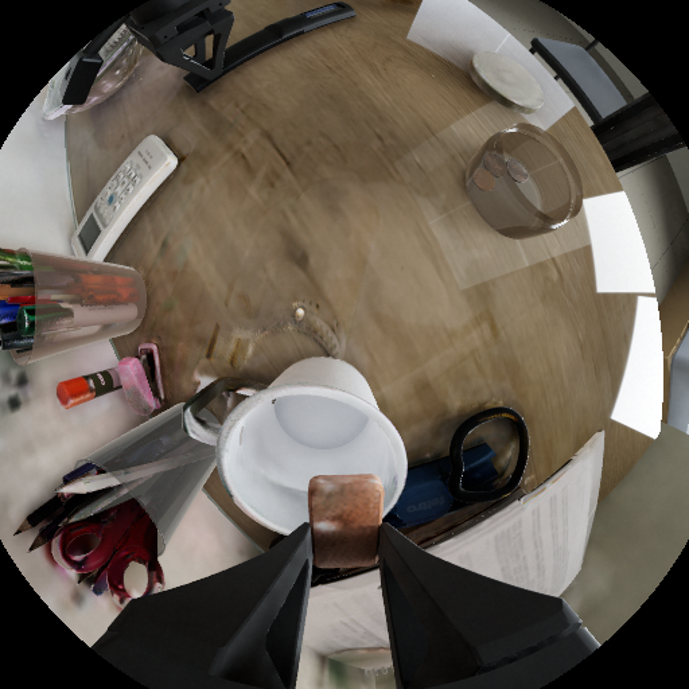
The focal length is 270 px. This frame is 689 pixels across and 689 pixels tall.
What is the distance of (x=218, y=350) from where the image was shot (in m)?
0.199

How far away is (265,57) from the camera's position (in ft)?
0.509

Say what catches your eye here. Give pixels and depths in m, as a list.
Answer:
- clear coin jar (551, 209): 0.171 m
- brown rubber (359, 514): 0.081 m
- clear pen cup (69, 300): 0.102 m
- red scissors (124, 521): 0.096 m
- white mug (307, 400): 0.194 m

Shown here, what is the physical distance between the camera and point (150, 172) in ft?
0.516

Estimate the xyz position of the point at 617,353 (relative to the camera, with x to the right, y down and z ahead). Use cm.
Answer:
(31.6, 1.0, 20.3)

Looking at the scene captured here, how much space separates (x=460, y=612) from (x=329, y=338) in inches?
7.16

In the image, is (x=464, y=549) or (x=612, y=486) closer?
(x=464, y=549)

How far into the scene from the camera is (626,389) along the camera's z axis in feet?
0.691

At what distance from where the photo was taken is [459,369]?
203 millimetres

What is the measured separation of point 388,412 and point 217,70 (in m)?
0.354

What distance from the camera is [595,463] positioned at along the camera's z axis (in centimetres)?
13.6

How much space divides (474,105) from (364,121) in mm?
115

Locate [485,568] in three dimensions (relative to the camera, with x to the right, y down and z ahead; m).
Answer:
(0.102, 0.163, 0.132)

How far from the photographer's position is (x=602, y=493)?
236 millimetres

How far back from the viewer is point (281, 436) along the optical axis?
0.187 meters

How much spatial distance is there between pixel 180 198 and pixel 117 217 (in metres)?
0.064

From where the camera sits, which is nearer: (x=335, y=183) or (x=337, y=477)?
(x=337, y=477)

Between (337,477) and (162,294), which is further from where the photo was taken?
(162,294)
